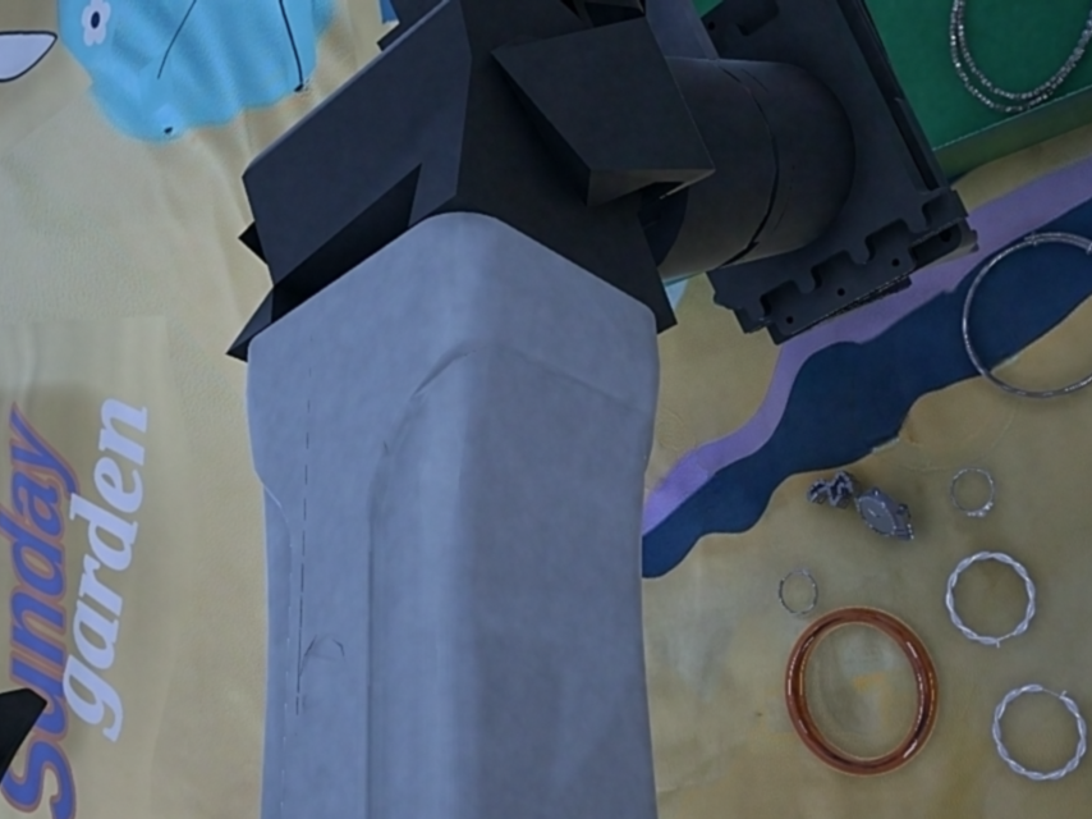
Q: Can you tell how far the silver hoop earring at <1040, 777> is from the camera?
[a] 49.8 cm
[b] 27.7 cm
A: a
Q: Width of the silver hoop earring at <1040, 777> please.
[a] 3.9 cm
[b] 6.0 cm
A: a
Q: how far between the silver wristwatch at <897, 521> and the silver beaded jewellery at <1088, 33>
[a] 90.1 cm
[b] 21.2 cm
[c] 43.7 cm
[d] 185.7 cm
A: b
